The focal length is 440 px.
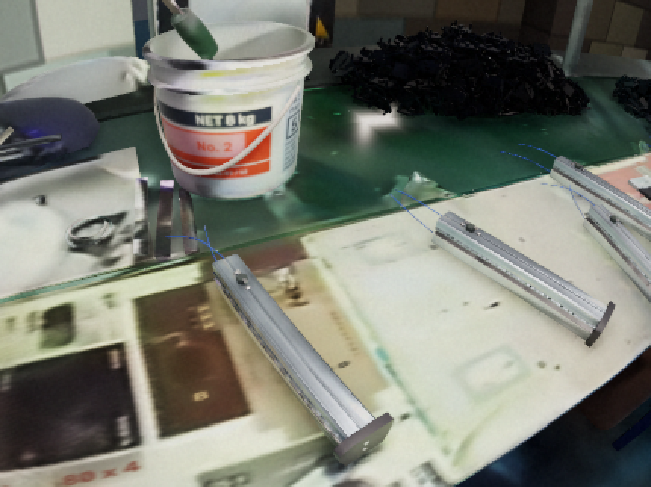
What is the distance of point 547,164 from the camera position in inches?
29.40

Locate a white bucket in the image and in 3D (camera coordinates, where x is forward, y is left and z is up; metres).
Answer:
(252, 112), at (0.518, 0.090, 0.159)

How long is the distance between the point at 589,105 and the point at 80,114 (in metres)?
1.279

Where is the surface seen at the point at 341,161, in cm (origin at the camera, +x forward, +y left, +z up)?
(69.9, -2.5, 13.2)

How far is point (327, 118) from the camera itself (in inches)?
32.40

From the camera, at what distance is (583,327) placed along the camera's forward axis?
1.371 feet

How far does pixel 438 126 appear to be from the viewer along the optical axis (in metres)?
0.831

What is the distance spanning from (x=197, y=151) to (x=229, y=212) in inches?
3.59

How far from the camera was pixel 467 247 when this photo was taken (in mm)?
501

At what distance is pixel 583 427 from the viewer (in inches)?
41.83

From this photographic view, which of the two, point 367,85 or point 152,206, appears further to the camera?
point 367,85

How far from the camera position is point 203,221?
56.1 centimetres

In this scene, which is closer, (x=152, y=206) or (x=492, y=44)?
(x=152, y=206)

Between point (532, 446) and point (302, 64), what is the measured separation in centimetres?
110.3

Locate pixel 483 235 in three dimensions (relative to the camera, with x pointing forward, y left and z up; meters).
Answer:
(0.498, -0.186, 0.009)

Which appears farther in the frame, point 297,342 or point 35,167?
point 35,167

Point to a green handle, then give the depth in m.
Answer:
(182,21), 0.404 m

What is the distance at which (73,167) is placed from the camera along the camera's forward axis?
2.065 feet

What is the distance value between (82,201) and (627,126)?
4.145ft

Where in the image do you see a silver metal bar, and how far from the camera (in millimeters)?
(566, 177), 667 millimeters
